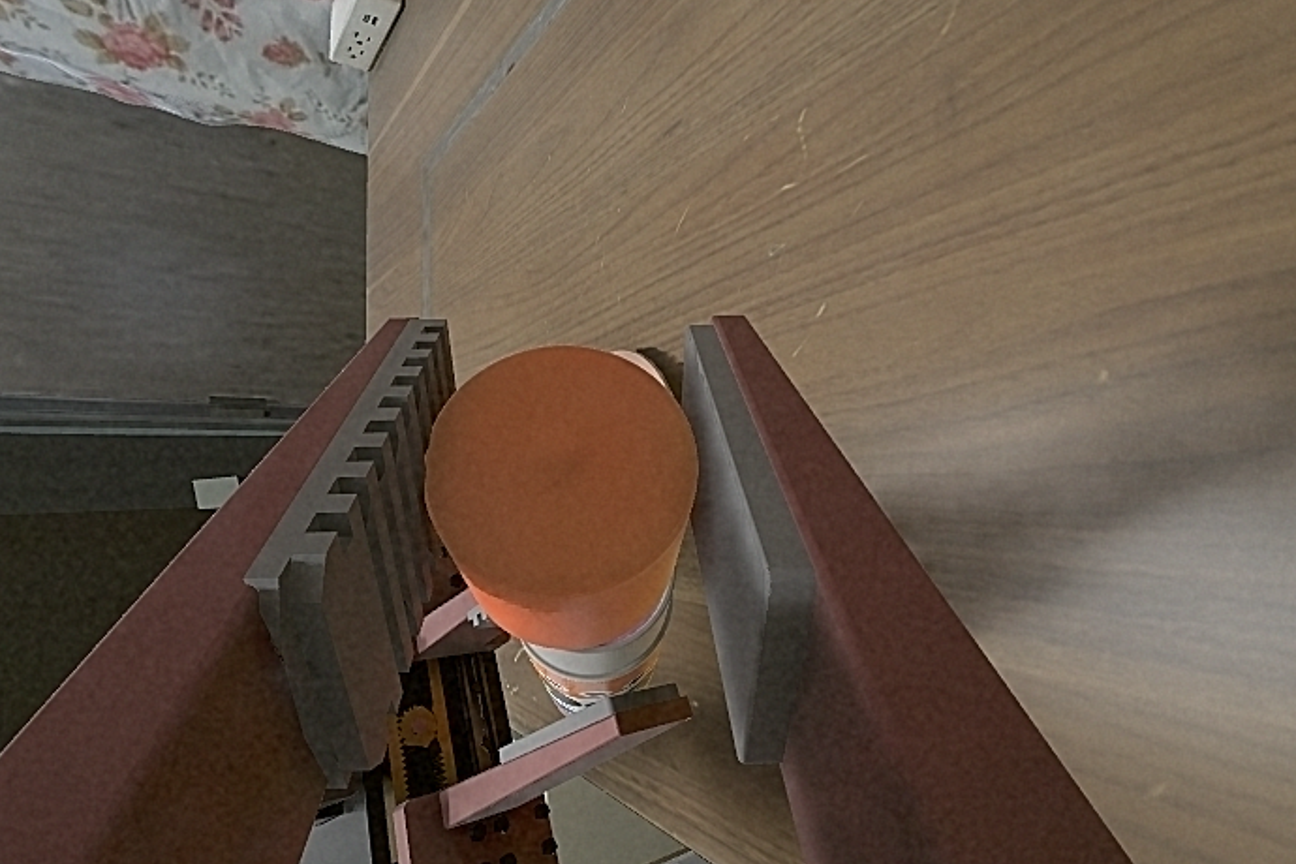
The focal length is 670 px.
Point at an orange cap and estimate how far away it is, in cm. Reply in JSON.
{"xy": [530, 462], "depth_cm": 6.4}
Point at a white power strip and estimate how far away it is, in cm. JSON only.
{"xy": [355, 34], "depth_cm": 74.5}
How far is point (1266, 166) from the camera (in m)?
0.148
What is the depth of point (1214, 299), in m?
0.155
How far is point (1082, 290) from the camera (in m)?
0.177
